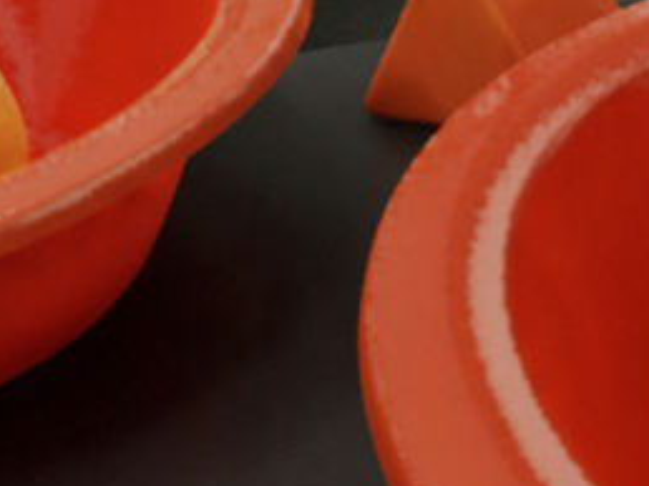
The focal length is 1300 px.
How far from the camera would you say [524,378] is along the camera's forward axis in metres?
0.12

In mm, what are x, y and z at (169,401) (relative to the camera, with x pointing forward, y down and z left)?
(208, 25, 25)

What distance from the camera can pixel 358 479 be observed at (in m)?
0.19

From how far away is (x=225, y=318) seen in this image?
8.88 inches

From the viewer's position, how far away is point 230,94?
0.18m

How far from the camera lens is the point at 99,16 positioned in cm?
27.4

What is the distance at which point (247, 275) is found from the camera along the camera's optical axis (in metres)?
0.24

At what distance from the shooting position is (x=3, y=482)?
0.640ft

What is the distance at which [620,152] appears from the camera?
0.17 metres

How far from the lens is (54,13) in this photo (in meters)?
0.28
